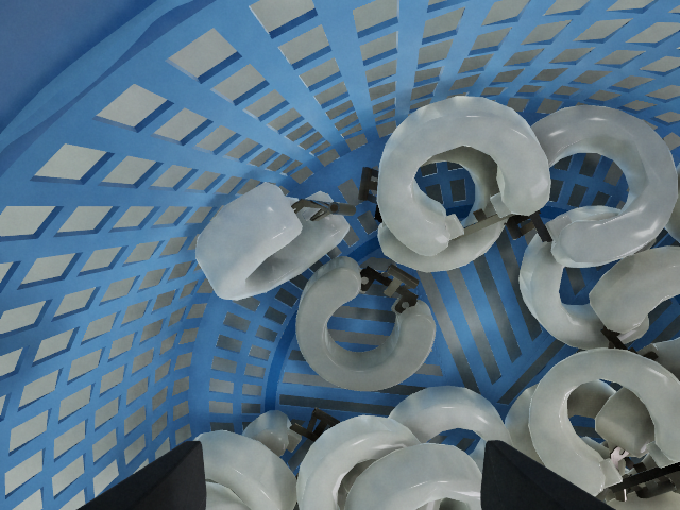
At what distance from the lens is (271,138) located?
0.104 metres

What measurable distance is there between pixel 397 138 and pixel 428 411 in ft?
0.276

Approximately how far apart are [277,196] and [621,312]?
95 millimetres

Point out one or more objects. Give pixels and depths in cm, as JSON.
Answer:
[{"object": "blue plastic basket", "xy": [68, 57], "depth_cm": 5.0}, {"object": "white float", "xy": [371, 375], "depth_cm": 15.2}]

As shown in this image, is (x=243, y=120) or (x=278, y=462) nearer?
(x=243, y=120)

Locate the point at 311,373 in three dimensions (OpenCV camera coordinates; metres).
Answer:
(-0.009, 0.039, 0.167)

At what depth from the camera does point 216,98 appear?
0.073 m

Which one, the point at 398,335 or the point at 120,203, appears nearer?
the point at 120,203

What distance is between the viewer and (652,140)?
0.414ft

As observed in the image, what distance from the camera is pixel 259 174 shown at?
0.408 ft

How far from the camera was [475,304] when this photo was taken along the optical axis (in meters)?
0.159

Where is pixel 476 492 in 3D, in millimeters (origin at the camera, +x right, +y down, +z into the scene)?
(36, 63, 134)

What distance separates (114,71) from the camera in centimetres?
5.4

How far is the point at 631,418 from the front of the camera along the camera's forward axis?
140mm

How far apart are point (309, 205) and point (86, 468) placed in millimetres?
88

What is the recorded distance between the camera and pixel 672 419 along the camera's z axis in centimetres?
12.6

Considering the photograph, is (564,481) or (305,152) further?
(305,152)

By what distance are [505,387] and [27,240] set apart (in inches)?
5.70
